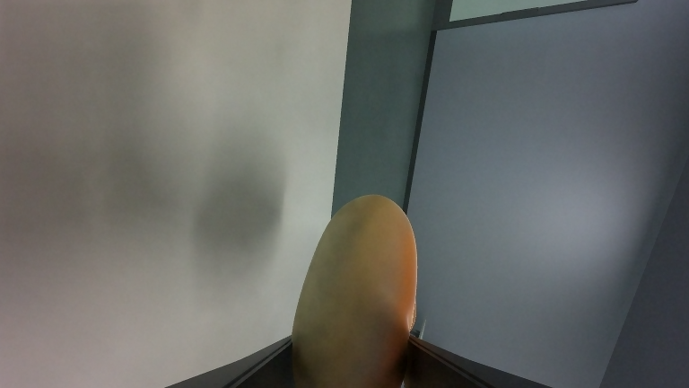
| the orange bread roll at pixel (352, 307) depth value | 2.5 in |
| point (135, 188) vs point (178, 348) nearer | point (135, 188) |
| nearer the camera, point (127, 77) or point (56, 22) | point (56, 22) |
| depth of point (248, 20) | 6.3 in |
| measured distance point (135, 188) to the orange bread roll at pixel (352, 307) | 5.3 in |
